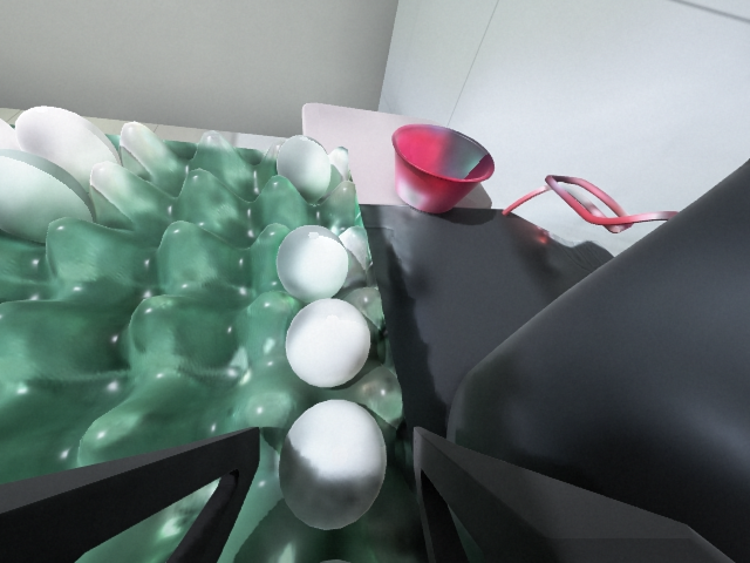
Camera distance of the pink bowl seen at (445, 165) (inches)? 15.8
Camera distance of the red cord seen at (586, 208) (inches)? 12.1
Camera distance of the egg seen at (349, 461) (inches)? 3.3
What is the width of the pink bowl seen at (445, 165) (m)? 0.127
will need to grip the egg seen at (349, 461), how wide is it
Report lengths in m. 0.039
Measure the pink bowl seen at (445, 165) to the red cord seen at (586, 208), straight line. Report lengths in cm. 19.5
